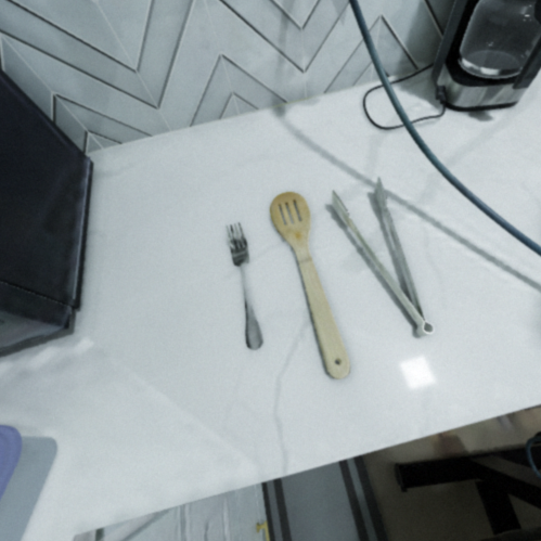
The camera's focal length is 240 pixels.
Need to know the nearer one: the spot at pixel (454,209) or the spot at pixel (224,414).
Answer: The spot at pixel (224,414).
Give the depth of the glass coffee pot at (537,5) relative to the camera.
Answer: About 0.308 m from the camera.
Pick the farther one: the spot at pixel (527,234) or the spot at pixel (337,159).
Answer: The spot at pixel (337,159) is further away.
Quick one: depth of the spot at pixel (453,518)?
Answer: About 0.747 m from the camera.
Which sits closer to the camera, the spot at pixel (162,101) or the spot at pixel (53,403), in this frame?
Answer: The nearer one is the spot at pixel (53,403).
